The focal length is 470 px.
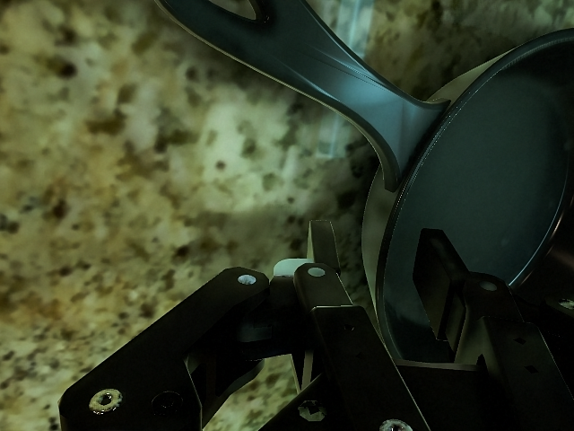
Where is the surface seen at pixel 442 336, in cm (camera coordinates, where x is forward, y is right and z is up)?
(14.0, 4.6, -3.6)

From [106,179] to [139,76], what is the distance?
3.3cm

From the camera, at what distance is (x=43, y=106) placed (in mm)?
131

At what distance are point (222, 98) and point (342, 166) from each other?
5.5 centimetres

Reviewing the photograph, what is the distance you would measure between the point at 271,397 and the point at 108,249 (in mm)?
104

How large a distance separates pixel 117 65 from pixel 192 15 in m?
0.04

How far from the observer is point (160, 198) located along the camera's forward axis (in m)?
0.15

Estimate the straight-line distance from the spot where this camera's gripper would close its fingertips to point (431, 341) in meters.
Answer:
0.08

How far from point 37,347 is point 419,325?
16.4 centimetres

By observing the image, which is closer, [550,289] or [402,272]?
[402,272]

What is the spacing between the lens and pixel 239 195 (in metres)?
0.17

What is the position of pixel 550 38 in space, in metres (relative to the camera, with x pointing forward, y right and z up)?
(0.160, 0.089, 0.060)

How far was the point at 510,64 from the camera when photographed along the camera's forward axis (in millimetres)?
186

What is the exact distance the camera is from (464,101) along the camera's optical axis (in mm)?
153

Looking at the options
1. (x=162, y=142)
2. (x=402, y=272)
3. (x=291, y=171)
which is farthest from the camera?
(x=402, y=272)

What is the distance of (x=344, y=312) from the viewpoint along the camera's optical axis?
0.10 metres

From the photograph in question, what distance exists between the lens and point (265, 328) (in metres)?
0.12

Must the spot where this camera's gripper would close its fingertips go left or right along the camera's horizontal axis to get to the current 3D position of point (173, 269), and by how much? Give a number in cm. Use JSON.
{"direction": "left", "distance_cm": 7.1}

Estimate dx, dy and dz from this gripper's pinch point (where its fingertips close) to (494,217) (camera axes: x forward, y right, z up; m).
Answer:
(0.057, 0.069, 0.011)

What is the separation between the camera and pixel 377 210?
17.5cm

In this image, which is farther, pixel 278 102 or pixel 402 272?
pixel 402 272

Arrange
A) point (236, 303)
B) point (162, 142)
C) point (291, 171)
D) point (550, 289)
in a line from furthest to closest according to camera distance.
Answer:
point (550, 289) > point (291, 171) > point (162, 142) > point (236, 303)

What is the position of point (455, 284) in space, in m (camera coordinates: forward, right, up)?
(0.134, 0.048, -0.019)

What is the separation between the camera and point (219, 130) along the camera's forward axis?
6.14 inches

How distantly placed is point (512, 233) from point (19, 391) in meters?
0.23

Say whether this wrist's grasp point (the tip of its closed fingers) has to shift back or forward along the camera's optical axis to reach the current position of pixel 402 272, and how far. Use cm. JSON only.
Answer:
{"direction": "forward", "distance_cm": 4.2}

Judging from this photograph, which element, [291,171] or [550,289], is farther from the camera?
[550,289]
